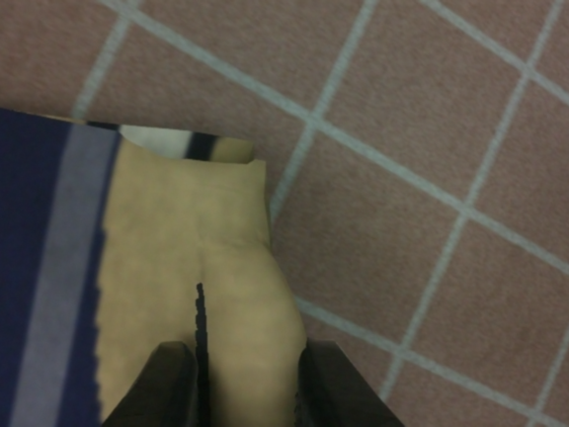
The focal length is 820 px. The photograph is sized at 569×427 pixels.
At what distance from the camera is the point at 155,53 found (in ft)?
0.56

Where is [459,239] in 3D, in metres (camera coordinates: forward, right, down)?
(0.204, 0.044, 0.007)

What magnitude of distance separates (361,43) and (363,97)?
0.01m

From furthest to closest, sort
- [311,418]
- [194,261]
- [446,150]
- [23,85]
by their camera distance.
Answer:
[446,150] → [23,85] → [194,261] → [311,418]

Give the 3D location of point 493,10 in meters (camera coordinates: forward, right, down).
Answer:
(0.201, 0.051, -0.050)

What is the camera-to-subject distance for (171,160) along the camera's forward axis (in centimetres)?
12.6

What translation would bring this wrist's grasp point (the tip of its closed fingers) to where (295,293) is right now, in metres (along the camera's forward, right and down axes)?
(0.070, 0.008, -0.009)

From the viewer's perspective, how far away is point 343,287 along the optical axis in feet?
0.63

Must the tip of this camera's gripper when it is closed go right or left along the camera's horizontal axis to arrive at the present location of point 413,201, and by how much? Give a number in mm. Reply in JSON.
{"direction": "right", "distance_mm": 36}

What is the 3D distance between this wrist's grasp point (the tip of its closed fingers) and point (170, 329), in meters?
0.02

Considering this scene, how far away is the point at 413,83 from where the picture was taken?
0.637ft

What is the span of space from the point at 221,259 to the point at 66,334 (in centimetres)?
3.5

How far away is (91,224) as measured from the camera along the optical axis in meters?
0.13

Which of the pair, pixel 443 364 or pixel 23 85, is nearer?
pixel 23 85

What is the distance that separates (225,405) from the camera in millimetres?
104

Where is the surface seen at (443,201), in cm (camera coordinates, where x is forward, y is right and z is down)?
(20.1, 3.9, -0.3)

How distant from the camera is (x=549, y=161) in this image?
0.698 feet

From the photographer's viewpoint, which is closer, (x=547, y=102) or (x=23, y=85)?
(x=23, y=85)

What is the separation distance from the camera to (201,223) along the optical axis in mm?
119

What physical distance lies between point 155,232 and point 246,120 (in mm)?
63

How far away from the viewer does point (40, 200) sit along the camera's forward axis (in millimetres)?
131

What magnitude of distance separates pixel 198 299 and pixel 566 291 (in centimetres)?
13.6

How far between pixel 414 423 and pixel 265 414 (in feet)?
0.37

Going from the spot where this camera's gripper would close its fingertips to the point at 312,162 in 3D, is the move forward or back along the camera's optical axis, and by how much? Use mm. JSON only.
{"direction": "forward", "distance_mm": 68}

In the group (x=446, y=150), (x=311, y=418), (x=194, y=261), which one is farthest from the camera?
(x=446, y=150)

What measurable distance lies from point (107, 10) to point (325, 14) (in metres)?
0.05
